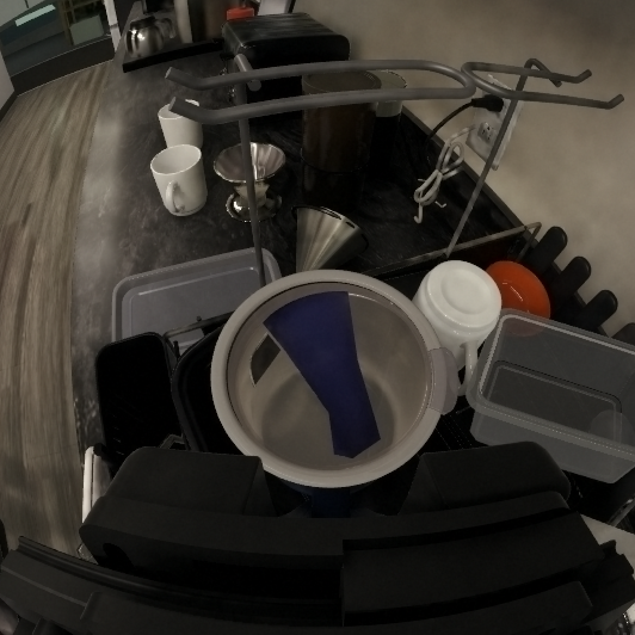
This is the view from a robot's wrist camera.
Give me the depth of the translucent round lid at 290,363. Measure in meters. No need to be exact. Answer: 0.15
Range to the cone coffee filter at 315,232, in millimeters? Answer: 421
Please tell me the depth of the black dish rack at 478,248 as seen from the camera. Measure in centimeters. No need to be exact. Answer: 34
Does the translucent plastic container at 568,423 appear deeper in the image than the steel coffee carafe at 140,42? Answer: No.
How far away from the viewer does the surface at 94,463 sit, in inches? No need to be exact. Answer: 7
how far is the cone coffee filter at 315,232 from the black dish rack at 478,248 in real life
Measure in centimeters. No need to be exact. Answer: 19
